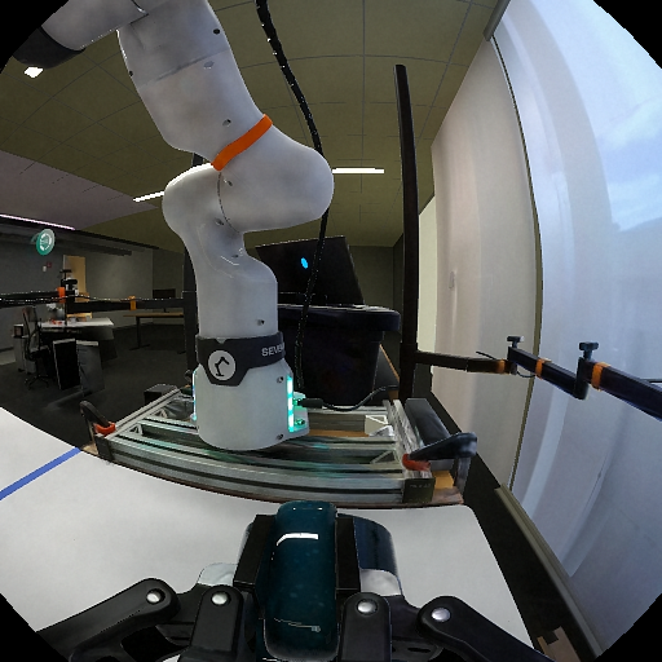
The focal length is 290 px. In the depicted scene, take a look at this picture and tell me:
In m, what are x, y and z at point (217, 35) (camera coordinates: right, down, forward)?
(-0.109, -0.285, 0.160)

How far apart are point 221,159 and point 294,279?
60.9cm

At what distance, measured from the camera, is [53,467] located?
270 millimetres

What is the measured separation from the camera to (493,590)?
0.513 feet

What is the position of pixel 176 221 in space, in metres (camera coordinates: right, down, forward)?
(-0.208, -0.147, 0.335)

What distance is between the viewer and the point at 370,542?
0.12m

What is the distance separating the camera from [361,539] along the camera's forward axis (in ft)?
0.39

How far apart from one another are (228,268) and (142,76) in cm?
24.1

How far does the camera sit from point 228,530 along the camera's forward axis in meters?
0.25

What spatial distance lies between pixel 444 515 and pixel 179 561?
295 mm

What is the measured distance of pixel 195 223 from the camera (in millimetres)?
320

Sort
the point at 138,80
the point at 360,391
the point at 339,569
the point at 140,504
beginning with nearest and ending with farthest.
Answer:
1. the point at 339,569
2. the point at 138,80
3. the point at 140,504
4. the point at 360,391

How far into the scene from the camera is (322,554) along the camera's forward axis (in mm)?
79

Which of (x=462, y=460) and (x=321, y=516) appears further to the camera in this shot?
(x=462, y=460)

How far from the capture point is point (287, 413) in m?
0.37

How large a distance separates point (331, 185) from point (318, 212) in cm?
3.8

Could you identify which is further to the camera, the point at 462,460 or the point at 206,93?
the point at 462,460

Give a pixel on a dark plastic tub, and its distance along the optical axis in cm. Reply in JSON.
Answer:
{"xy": [353, 316], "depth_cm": 55.9}
